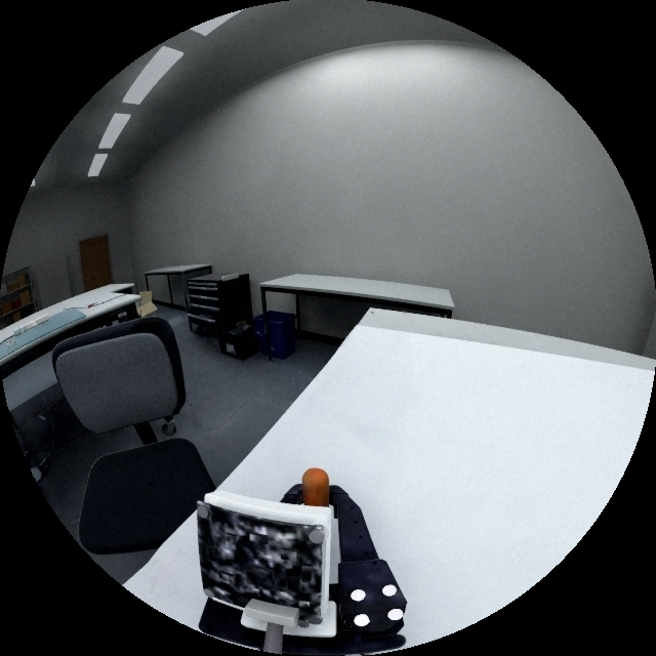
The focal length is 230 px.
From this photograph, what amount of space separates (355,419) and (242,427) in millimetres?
1369

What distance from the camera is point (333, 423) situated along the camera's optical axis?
218 mm

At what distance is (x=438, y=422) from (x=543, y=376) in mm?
258

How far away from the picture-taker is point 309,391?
270 mm

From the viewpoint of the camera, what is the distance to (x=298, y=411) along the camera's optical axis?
0.235 meters

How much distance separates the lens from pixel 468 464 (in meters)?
0.153

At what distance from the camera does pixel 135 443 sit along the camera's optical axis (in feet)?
3.296

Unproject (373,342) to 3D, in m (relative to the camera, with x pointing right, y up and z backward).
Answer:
(0.081, -0.026, -0.399)

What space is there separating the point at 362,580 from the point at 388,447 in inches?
6.13

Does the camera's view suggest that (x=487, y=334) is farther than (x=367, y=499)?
Yes

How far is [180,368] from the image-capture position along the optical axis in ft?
2.103

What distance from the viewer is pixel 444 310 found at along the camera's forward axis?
131.6 centimetres

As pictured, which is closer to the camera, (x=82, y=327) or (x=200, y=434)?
(x=82, y=327)

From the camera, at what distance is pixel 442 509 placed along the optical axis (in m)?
0.118

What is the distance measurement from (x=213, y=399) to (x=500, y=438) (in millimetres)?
1819

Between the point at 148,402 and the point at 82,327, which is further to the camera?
the point at 82,327

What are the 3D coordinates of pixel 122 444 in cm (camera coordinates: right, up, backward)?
(-141.1, -79.8, -95.5)
